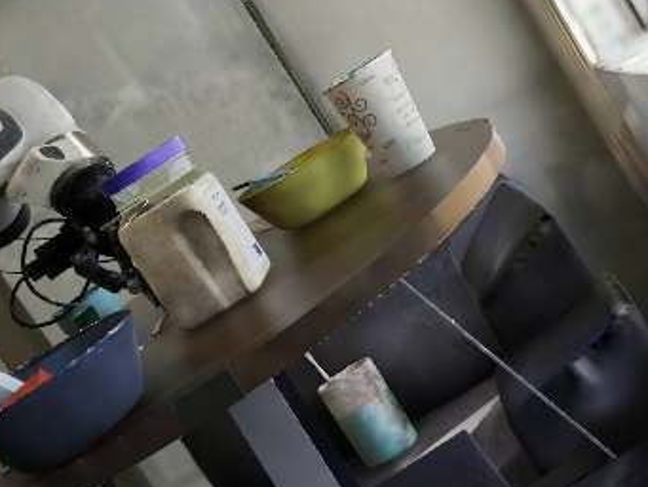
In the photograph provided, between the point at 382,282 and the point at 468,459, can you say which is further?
the point at 468,459

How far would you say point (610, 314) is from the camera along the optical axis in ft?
5.311

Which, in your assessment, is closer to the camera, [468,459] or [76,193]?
[76,193]

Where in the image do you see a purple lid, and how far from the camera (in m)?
(120,181), 0.951 m

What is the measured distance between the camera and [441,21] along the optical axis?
2.541 meters

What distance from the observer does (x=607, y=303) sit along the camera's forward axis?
1.655 m

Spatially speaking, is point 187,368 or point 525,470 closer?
point 187,368

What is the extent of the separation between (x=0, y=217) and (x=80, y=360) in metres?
0.476

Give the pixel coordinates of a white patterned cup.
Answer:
[377,107]

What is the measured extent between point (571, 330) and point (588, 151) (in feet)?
3.395

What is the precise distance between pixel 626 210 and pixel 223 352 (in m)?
2.026

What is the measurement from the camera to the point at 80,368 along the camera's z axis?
0.764m

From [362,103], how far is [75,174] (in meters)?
0.332

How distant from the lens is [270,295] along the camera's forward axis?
0.915 meters

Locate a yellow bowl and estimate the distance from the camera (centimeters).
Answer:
(316, 187), 113.5 centimeters

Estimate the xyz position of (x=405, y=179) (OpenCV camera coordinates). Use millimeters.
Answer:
(87, -68, 1062)

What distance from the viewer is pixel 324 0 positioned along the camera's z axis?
8.316 ft

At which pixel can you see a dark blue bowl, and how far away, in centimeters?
(99, 366), 77.7 centimeters

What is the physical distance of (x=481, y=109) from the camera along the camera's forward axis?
258.4cm

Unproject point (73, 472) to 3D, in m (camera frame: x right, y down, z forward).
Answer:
(-0.194, 0.177, 0.772)

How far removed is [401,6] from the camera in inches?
99.81

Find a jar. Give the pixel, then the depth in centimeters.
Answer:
(217,244), 96.5 centimeters
